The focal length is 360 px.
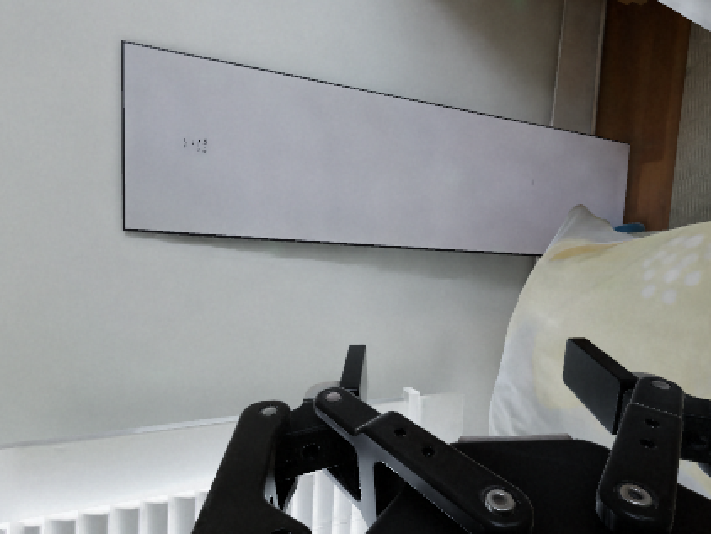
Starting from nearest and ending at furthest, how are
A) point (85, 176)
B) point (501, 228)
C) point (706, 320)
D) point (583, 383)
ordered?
point (583, 383)
point (706, 320)
point (85, 176)
point (501, 228)

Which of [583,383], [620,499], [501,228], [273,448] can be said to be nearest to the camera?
[620,499]

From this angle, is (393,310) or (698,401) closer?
(698,401)

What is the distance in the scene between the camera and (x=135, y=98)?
733 millimetres

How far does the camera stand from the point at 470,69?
3.194 feet

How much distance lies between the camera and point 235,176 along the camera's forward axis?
2.510 ft

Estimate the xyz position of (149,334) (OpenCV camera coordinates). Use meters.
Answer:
(-0.401, 0.141, 0.737)

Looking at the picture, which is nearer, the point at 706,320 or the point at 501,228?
the point at 706,320

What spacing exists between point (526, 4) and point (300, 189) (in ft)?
2.786

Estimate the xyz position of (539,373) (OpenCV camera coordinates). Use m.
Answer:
(0.239, 0.139, 0.433)

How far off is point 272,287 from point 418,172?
42.4 cm

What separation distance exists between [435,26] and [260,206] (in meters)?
0.640

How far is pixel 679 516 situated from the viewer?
0.061m

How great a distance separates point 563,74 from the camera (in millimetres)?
1062

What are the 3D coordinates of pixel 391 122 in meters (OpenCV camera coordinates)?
(0.088, -0.316, 0.838)

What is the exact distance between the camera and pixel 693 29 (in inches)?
34.58

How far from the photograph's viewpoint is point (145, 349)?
734mm

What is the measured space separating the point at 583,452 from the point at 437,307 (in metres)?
0.874

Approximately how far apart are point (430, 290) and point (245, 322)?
1.508 ft

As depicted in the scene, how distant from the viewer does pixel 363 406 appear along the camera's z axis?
0.331 ft

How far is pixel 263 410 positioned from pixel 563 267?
0.443 m

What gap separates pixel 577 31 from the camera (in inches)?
42.48

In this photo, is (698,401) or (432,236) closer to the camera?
(698,401)
